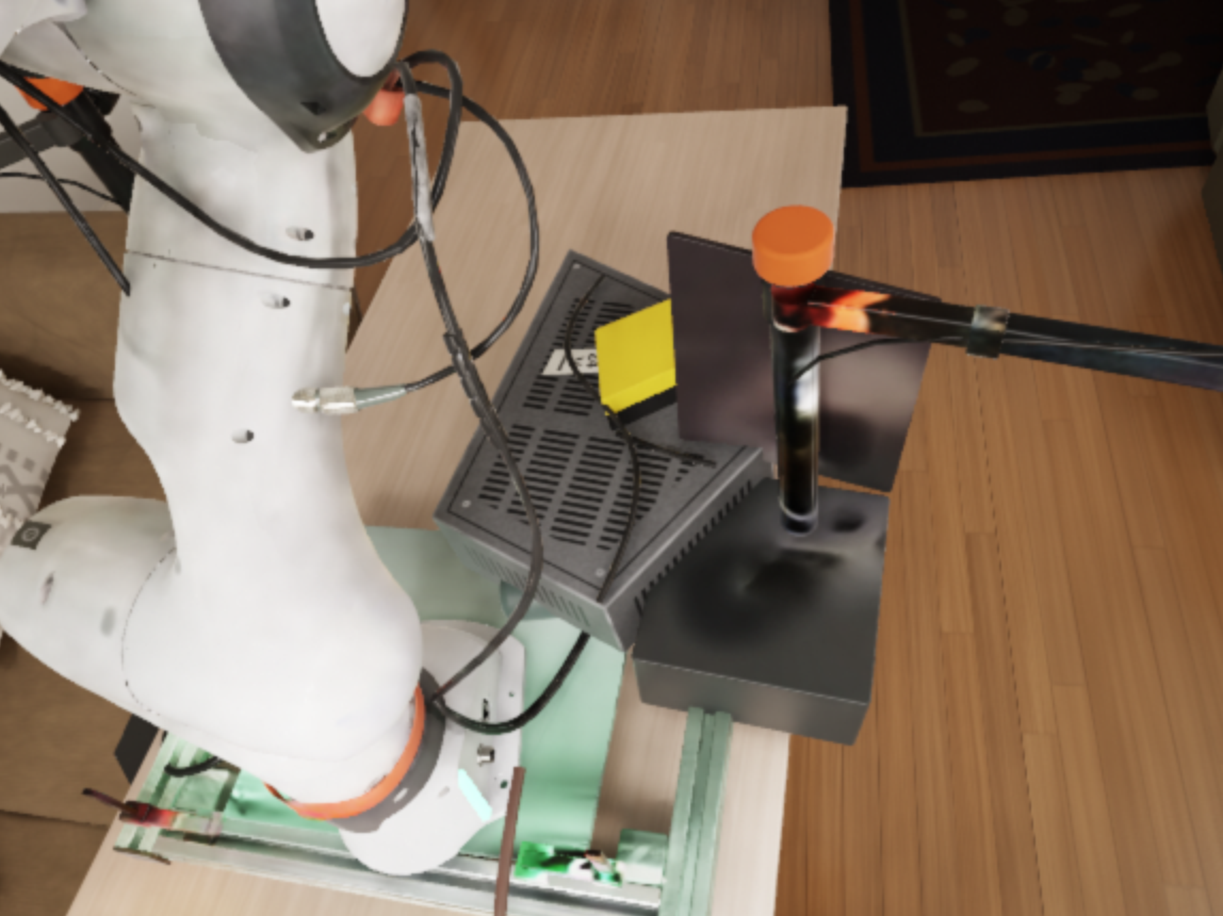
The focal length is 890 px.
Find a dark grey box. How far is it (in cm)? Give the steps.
Pixel: (729, 650)
Edge pixels: (661, 579), (877, 622)
Apparent span = √((877 - 661)² + (622 - 579)²) = 220 px
Actual span ≈ 18.3 cm
Distance from the camera = focal length × actual span / apparent span = 890 × 18.3 / 220 = 74.0 cm
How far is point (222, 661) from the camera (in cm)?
42.7
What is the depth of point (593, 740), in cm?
76.5
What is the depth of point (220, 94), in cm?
36.2
